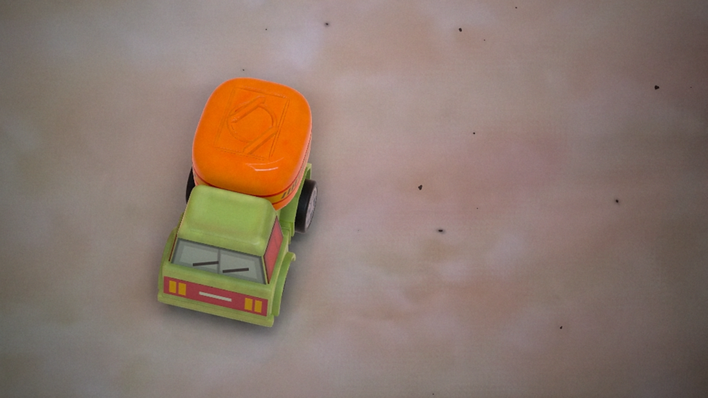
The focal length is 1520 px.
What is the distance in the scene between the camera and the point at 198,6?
0.41 metres

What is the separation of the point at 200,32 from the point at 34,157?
0.06 m

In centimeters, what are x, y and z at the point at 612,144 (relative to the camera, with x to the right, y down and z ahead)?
(6.6, -1.4, 38.9)

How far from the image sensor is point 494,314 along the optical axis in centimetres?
36.0

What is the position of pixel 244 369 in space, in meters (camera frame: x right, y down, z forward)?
(-0.025, 0.039, 0.351)

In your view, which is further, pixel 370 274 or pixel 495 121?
pixel 495 121

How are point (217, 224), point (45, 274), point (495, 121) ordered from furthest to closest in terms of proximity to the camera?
point (495, 121)
point (45, 274)
point (217, 224)

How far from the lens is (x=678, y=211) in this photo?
0.38 m

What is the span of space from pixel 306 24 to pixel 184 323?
3.78 inches

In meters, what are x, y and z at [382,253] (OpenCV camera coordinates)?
(0.007, 0.013, 0.369)

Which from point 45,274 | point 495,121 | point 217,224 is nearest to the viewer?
point 217,224

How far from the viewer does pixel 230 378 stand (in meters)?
0.35

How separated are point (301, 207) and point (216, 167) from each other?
3.0 centimetres

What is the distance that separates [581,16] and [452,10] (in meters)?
0.04

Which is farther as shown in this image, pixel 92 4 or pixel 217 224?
pixel 92 4

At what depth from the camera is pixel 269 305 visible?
347 millimetres

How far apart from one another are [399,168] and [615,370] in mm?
75

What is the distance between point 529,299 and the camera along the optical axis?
1.191 ft

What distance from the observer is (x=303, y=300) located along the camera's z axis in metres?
0.36

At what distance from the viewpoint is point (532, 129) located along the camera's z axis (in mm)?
391

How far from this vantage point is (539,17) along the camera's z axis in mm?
412

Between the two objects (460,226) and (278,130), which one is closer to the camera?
(278,130)

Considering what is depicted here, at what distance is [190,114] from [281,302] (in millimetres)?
61
